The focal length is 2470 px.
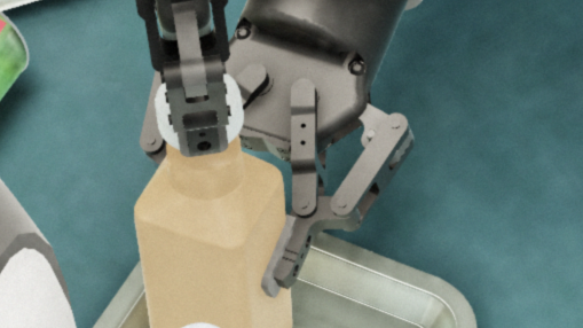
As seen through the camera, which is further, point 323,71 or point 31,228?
point 323,71

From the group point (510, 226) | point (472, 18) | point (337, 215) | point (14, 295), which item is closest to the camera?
point (14, 295)

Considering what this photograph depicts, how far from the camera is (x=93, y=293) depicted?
4.243ft

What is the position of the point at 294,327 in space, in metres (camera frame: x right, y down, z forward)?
(0.002, 0.084, 1.269)

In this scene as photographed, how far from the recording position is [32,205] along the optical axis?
52.44 inches

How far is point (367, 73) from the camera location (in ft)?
4.028

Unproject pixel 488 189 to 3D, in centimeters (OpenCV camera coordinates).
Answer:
(10.5, 1.4, 132.0)

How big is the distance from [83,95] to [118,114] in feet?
0.082

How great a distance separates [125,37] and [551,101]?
245 mm

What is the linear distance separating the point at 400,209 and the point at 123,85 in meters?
0.179

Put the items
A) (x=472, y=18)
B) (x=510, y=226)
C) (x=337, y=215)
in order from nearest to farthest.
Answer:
(x=337, y=215) < (x=510, y=226) < (x=472, y=18)

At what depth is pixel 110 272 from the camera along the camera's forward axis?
130.1 centimetres

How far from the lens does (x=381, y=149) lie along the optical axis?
1.206 meters

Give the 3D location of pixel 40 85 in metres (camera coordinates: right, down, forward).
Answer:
(-0.141, -0.044, 1.385)

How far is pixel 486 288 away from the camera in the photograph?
4.200 ft

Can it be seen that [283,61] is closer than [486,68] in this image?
Yes

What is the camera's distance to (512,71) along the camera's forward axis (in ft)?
4.496

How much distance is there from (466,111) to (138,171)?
18.3 centimetres

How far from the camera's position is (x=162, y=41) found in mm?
1065

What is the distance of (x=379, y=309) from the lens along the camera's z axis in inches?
50.12

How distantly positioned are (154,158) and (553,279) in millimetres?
219

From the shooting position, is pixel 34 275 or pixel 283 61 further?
pixel 283 61

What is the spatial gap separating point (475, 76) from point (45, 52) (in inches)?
9.61
